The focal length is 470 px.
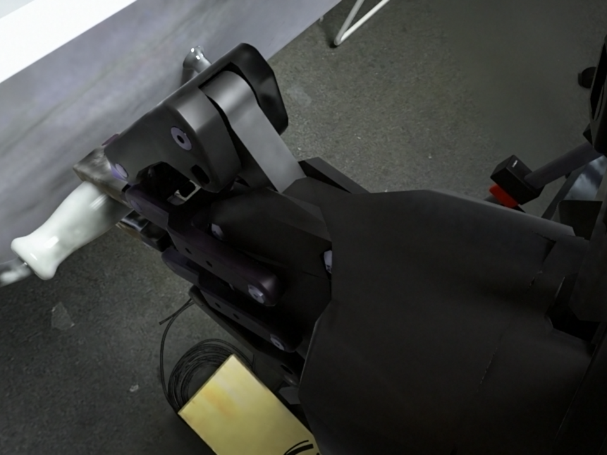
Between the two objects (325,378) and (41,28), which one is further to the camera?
(41,28)

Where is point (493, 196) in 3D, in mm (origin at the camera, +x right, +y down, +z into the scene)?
(186, -30, 478)

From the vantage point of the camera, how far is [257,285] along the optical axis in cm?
12.1

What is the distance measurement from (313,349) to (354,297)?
0.047ft

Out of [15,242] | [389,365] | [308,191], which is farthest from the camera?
[15,242]

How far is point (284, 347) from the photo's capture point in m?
0.14

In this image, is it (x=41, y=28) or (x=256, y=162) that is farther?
(x=41, y=28)

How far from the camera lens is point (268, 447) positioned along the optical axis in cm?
82.8

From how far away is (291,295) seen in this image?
0.13 metres

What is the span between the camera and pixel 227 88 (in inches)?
3.96

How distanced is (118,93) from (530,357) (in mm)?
175

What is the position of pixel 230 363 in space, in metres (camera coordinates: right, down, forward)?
(-0.133, 0.247, 0.853)

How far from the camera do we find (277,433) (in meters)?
0.84

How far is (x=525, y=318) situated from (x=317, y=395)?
0.137 feet

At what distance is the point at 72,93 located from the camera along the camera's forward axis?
16.3cm

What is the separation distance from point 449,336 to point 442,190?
47 millimetres

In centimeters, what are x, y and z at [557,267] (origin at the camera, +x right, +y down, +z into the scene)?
(4.5, 0.7, 8.7)

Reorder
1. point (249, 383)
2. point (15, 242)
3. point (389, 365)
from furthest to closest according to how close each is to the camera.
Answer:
point (249, 383) > point (15, 242) > point (389, 365)

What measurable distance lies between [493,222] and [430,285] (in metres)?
0.02

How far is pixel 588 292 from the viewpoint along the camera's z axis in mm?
73

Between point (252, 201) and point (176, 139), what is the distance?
2.3 centimetres

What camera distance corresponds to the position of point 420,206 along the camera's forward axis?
104 mm

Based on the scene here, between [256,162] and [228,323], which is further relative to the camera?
[228,323]
